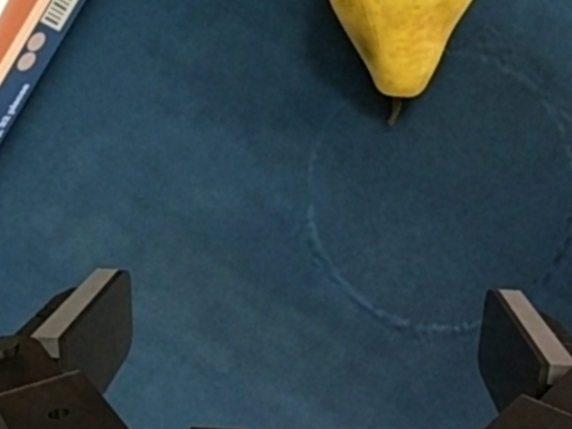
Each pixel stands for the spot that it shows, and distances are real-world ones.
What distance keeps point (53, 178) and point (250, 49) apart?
121 mm

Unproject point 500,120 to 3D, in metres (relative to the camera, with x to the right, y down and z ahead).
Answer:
(0.119, -0.052, 0.333)

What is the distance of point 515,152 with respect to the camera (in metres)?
0.334

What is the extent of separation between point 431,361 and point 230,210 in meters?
0.139

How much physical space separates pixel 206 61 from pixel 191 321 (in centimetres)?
13.6

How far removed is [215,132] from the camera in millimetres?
320

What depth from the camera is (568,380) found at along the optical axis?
0.329 feet

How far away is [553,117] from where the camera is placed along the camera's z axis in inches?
13.22

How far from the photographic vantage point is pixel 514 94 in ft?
1.093

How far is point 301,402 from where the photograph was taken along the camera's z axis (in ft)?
1.078

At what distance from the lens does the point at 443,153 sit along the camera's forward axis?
331 mm

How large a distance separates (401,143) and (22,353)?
0.257 metres

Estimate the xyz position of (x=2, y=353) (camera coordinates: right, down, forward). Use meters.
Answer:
(-0.046, 0.023, 0.102)

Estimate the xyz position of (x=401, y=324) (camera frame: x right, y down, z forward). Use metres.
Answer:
(0.064, 0.060, 0.332)

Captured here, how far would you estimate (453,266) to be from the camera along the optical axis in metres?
0.334

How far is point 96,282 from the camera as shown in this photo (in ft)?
0.446

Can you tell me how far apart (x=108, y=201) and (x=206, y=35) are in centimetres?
10.0

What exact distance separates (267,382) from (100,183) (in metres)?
0.136
